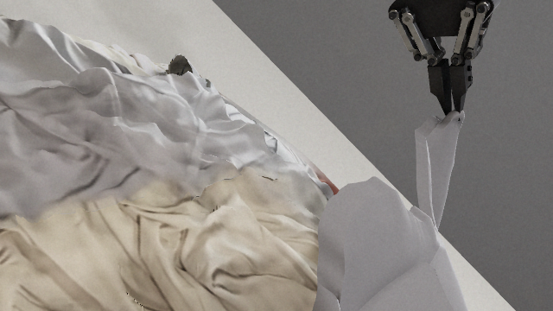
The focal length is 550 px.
In this image, the depth of the spot at column 69, row 168 is roughly 38.1 centimetres.
From the spot at column 137, row 166 to the spot at column 363, row 282 it is 23.3 centimetres.
A straight line from the spot at column 62, row 183 to the spot at column 335, row 231 would be 23.1 centimetres long.
Measured in 3D, the distance from the spot at column 47, row 28 to the spot at column 69, row 168 is 20.1 centimetres.
Of the spot at column 257, row 57 and the spot at column 62, row 183, the camera is farther from the spot at column 257, row 57.
The estimated depth of the spot at column 335, row 231 from the camera is 22.3 centimetres.
The camera's distance to the spot at column 363, row 282 comes out to 23.7 centimetres.
The camera depth at the spot at column 137, row 166 is 41.5 centimetres.
